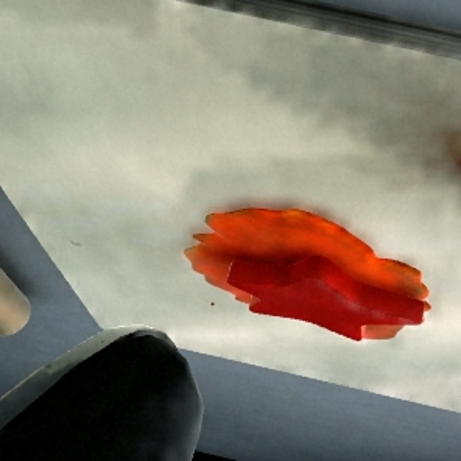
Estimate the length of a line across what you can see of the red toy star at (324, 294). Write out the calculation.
True size ≈ 7.4 cm
Edges: (228, 268), (421, 321)
Size in the image = √((421 − 228)² + (321 − 268)²) = 200 px
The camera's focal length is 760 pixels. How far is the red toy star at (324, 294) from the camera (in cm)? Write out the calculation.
Distance = focal length × true size / size in the image = 760 × 7.4 / 200 = 28.1 cm
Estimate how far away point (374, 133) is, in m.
0.200
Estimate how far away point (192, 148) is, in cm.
22.8
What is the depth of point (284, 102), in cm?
19.6
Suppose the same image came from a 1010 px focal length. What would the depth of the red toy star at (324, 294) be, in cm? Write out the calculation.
Distance = focal length × true size / size in the image = 1010 × 7.4 / 200 = 37.4 cm
